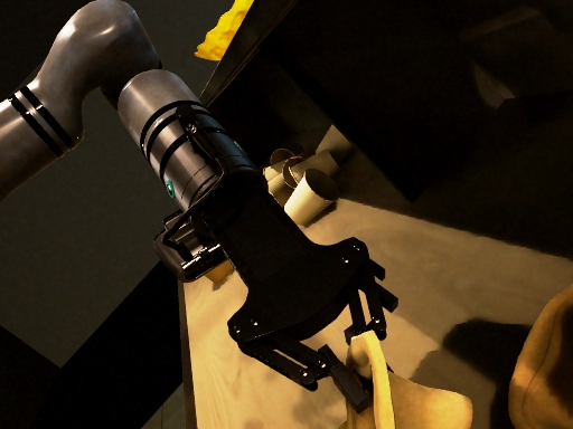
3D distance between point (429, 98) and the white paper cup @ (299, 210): 33.3 centimeters
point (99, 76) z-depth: 38.9 centimeters
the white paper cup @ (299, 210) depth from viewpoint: 89.1 centimeters
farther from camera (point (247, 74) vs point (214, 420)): Point (247, 74)
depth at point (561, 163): 46.6 centimeters
